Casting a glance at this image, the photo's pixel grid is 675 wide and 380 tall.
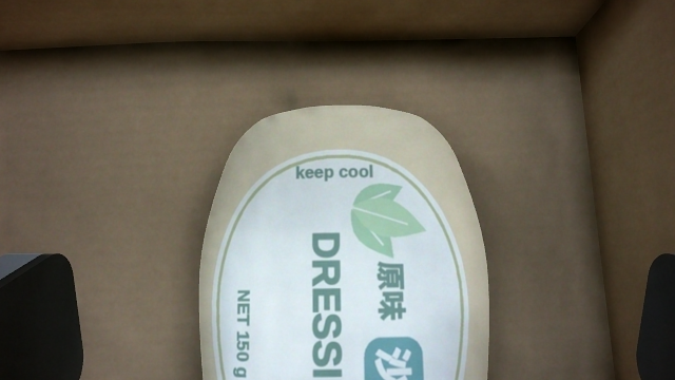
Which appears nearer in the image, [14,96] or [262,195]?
[262,195]

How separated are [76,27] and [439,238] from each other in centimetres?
12.7

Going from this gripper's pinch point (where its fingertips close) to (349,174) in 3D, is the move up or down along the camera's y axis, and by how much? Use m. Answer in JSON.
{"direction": "up", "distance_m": 0.021}

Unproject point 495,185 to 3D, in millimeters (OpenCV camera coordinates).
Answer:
(49, -1, 156)

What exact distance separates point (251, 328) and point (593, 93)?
123 mm

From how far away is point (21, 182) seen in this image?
0.156m

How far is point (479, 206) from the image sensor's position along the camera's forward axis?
154 millimetres

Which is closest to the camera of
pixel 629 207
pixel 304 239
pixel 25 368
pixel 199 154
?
pixel 25 368

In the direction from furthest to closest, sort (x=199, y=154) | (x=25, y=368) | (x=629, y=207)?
(x=199, y=154)
(x=629, y=207)
(x=25, y=368)

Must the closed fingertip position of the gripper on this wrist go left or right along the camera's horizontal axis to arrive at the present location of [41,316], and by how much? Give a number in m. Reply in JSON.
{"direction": "left", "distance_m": 0.043}

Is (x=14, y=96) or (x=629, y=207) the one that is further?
(x=14, y=96)

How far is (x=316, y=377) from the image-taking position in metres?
0.108

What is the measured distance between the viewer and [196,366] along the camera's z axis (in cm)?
14.6

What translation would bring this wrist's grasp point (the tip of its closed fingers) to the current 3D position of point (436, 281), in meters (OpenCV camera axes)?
(0.019, 0.004, 0.033)

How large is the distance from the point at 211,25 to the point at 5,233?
3.53 inches

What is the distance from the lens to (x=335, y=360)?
0.109m

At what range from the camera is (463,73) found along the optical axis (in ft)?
0.533

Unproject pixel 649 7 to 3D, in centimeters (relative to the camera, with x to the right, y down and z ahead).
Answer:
(7.9, -4.6, 12.6)

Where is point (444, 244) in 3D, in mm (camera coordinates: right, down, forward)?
(25, 13, 116)

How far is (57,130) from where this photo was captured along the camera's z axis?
159mm

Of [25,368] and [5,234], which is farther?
[5,234]

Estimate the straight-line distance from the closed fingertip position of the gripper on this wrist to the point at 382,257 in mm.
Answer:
33

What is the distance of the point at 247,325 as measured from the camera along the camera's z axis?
0.369 feet

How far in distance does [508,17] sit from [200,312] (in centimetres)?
12.4

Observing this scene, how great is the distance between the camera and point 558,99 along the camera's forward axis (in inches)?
6.33

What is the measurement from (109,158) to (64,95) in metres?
0.026

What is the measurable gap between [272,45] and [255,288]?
0.086 meters
